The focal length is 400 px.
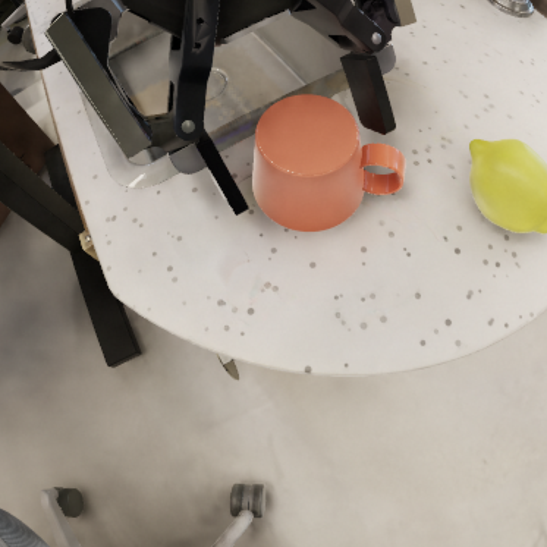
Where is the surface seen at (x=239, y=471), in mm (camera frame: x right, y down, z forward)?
(-50, 357, 667)

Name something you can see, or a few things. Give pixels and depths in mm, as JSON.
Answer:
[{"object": "yellow lemon", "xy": [512, 206], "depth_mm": 163}, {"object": "cup", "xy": [314, 194], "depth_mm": 167}]

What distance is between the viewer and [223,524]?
0.64 meters

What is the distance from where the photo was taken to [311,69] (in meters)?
0.29

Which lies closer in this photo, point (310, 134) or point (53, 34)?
point (53, 34)

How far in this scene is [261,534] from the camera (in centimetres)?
62.5

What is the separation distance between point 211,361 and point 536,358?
642mm

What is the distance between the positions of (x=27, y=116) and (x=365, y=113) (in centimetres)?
94.2

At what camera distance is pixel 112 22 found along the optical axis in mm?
112

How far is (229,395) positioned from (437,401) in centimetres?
38.3

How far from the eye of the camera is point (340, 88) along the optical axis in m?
0.22

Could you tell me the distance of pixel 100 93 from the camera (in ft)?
0.39

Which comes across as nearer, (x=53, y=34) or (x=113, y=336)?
(x=53, y=34)

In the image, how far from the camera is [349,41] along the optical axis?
15.0 centimetres

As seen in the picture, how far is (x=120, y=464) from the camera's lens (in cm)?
67.9

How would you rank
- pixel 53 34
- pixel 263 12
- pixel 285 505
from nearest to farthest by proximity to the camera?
1. pixel 53 34
2. pixel 263 12
3. pixel 285 505

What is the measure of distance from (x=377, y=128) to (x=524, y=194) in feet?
0.24

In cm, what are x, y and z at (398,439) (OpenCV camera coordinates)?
(23.0, 29.6, 66.4)
